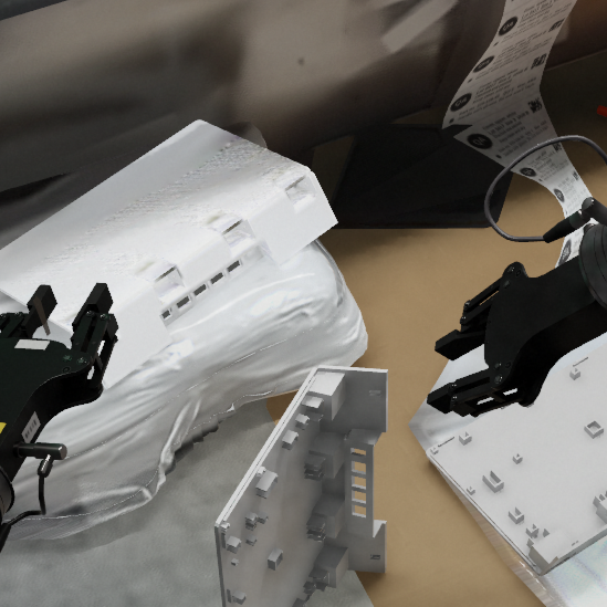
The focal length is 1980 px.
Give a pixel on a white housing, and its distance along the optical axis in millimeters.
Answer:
[292,540], 1281 millimeters

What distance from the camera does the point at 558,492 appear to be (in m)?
1.397

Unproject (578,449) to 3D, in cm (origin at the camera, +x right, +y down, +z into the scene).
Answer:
(19.7, 10.5, 142.1)

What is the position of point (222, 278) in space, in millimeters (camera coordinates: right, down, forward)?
(-57, -18, 1409)

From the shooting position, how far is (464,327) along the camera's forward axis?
1.207 meters

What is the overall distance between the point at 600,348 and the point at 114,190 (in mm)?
380

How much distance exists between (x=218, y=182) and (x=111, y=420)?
0.199 m

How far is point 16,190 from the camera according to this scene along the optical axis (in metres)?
1.496

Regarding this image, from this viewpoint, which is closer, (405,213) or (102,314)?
(102,314)

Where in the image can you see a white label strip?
(501, 118)

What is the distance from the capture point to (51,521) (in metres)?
1.370

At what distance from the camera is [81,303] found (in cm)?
136.1

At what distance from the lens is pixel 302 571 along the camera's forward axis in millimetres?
1327

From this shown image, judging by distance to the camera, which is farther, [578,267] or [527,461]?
[527,461]

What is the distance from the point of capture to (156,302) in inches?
53.81

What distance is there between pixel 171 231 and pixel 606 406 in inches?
13.41

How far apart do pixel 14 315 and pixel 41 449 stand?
0.121 meters

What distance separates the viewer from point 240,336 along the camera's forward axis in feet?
4.607

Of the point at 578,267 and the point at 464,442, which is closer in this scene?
the point at 578,267
